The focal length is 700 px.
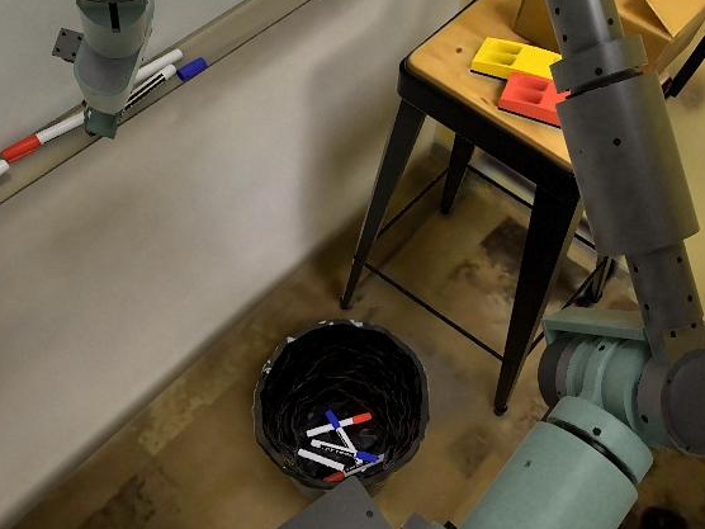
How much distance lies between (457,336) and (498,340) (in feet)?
0.312

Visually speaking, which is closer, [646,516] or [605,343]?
[605,343]

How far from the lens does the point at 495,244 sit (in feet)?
5.647

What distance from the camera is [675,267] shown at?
498 mm

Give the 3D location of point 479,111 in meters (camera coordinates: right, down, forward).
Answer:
(0.173, -0.208, 0.940)

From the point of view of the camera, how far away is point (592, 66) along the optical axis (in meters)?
0.479

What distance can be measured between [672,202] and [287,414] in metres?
0.996

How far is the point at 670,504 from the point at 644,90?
1187 mm

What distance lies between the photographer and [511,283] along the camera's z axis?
1.663 meters

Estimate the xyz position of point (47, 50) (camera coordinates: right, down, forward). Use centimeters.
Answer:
(-32.6, -22.9, 74.0)

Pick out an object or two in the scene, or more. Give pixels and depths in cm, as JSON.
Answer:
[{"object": "red-capped marker", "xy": [76, 123], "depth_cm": 79.8}, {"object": "yellow eraser", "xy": [509, 55], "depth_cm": 96.2}, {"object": "chair", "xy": [542, 147], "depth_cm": 90.7}, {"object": "red marker cap", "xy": [17, 150], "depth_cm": 77.0}]

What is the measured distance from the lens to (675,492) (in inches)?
55.76

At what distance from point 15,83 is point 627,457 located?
0.690m

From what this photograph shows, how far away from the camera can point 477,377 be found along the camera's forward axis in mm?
1534

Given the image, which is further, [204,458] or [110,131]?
[204,458]

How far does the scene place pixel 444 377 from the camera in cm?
153.2

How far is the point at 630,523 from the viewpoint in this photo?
138.2 centimetres

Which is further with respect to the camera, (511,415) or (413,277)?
(413,277)
